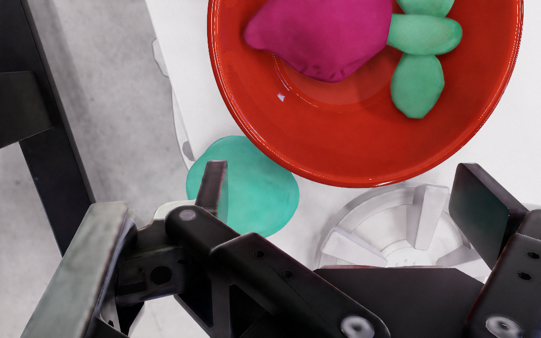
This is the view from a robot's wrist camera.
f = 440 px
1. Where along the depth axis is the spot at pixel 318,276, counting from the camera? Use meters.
Approximately 0.088 m.
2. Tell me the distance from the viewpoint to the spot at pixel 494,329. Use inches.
Somewhere near 3.0 in.
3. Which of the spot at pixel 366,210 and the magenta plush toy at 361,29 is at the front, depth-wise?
The magenta plush toy at 361,29 sits closer.
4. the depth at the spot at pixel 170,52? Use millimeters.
I'd estimate 279 mm.
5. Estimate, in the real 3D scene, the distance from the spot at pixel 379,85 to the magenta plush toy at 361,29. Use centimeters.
My estimate is 6.1 cm.
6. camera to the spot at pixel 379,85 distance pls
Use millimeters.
About 271 mm from the camera.
